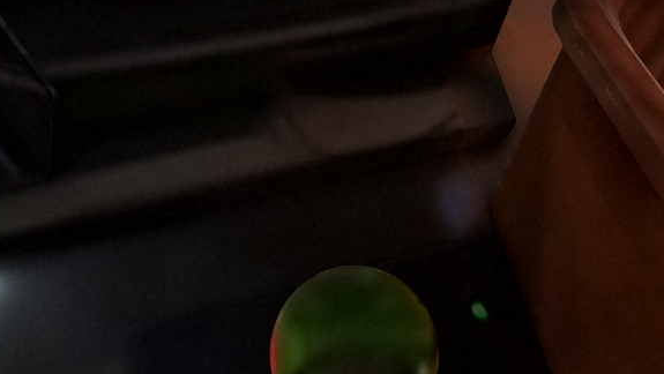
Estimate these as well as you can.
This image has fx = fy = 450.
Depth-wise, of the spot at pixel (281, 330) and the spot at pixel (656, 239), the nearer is the spot at pixel (656, 239).
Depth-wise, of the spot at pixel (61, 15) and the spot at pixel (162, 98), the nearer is the spot at pixel (61, 15).
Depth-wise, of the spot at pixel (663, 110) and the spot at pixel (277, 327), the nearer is the spot at pixel (663, 110).
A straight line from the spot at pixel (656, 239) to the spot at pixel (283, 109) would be 23.8 centimetres long.
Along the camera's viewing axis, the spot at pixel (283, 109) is 31.9 centimetres out.
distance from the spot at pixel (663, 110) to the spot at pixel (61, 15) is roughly 26.4 centimetres
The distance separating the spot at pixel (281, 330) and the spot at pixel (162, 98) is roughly 18.7 centimetres.
